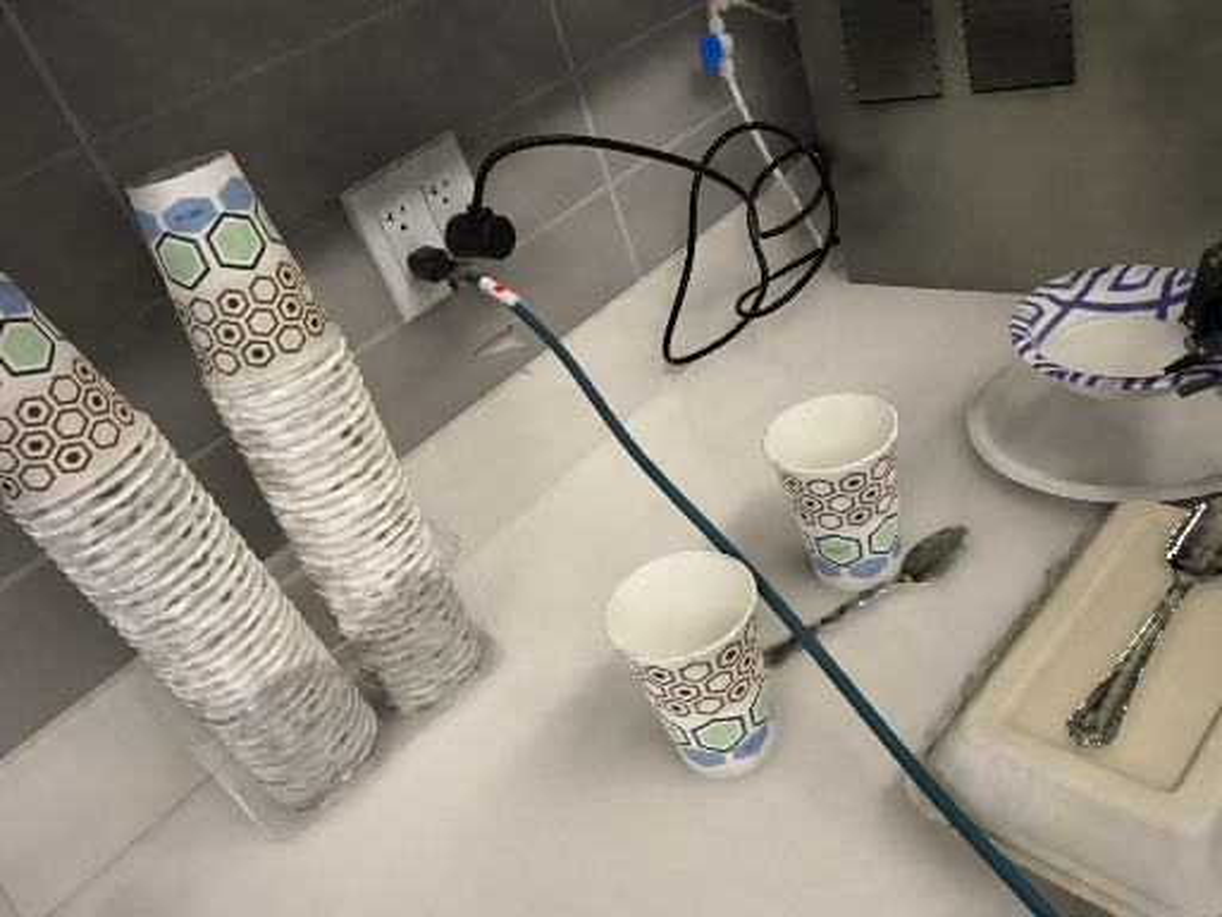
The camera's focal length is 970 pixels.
Across, is the patterned paper cup at pixel (679, 645) bigger than 4.8 inches? Reply YES or NO.
Answer:
NO
Looking at this picture, how long is the patterned paper cup at pixel (679, 645)?
Answer:
About 5 inches, I think.
the depth at the metal spoon at pixel (932, 552)?
Answer:
Estimated at 26 inches.
Can you tell how far the patterned paper cup at pixel (679, 645) is from the camera?
Answer:
It's roughly 24 inches from the lens.
